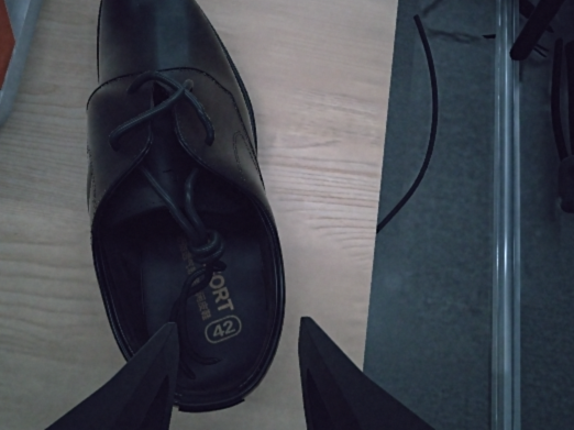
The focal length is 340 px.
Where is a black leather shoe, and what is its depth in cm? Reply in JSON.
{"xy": [159, 258], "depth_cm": 19.5}
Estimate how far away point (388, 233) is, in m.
0.989
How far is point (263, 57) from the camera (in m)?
0.265
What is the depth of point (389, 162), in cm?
102.8
